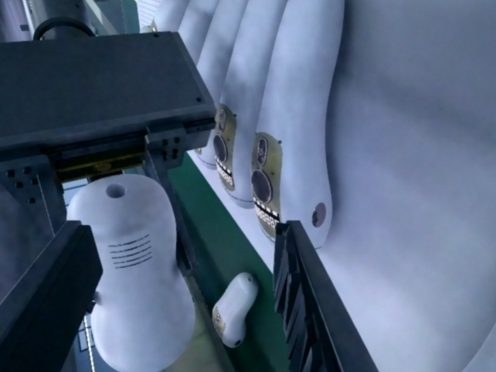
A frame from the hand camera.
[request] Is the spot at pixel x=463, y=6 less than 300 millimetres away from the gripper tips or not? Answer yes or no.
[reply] Yes
